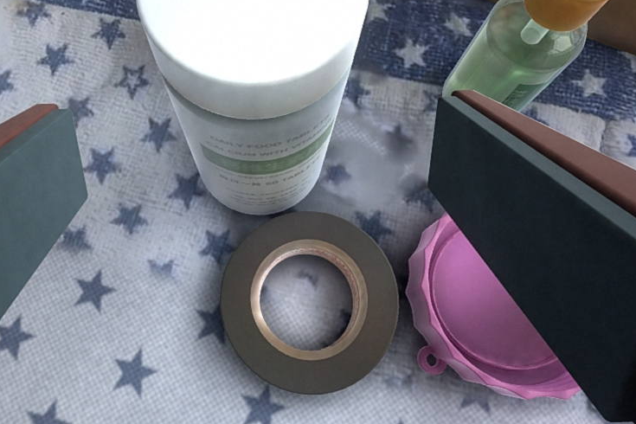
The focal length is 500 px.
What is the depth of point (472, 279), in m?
0.180
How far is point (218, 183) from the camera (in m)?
0.164
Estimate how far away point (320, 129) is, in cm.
13.1
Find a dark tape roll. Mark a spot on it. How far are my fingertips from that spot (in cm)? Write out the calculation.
Where the fingertips would meet: pixel (255, 133), depth ≈ 10.9 cm
Dark tape roll: pixel (279, 230), depth ≈ 17.6 cm
Forward = object depth − fingertip depth = 17.6 − 10.9 = 6.7 cm
Right of the fingertips ≈ 0.8 cm
Down from the fingertips ≈ 2.7 cm
Straight-line distance = √(forward² + right² + down²) = √(6.7² + 0.8² + 2.7²) = 7.3 cm
